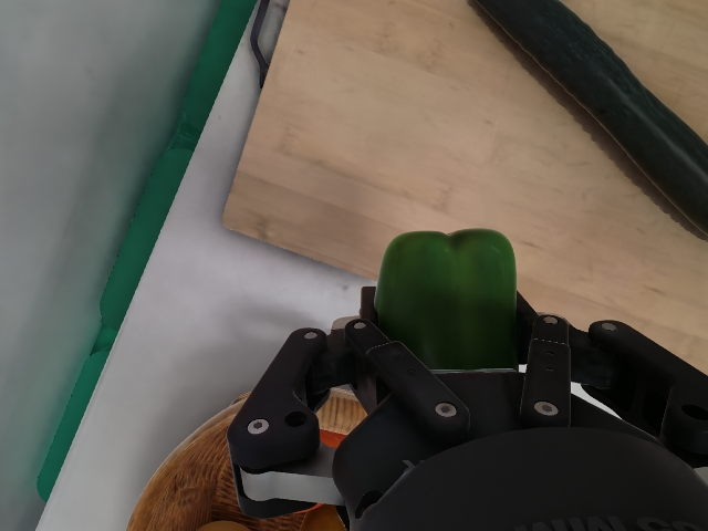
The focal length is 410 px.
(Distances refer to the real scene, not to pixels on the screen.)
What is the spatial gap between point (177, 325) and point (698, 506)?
1.214 ft

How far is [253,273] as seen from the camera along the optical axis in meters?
0.360

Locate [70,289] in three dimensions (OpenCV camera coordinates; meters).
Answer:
(-0.354, 0.030, 0.517)

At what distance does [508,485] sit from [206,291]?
33.6cm

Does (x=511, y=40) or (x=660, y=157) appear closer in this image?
(x=660, y=157)

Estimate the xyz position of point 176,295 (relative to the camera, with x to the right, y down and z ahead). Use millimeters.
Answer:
(-156, 27, 364)

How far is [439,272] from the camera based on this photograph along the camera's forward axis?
163mm

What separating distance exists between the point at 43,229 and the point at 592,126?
1.698ft

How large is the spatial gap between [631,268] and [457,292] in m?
0.251

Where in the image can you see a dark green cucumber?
[555, 44]

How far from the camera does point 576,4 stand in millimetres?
310

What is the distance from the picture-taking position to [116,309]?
57.6 centimetres

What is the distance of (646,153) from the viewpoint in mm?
291

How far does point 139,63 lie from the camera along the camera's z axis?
1.477 ft

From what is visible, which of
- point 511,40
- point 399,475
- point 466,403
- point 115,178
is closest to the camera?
point 399,475

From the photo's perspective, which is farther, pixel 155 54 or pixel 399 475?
pixel 155 54

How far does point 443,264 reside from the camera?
164 mm

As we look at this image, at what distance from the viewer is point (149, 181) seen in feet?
1.812
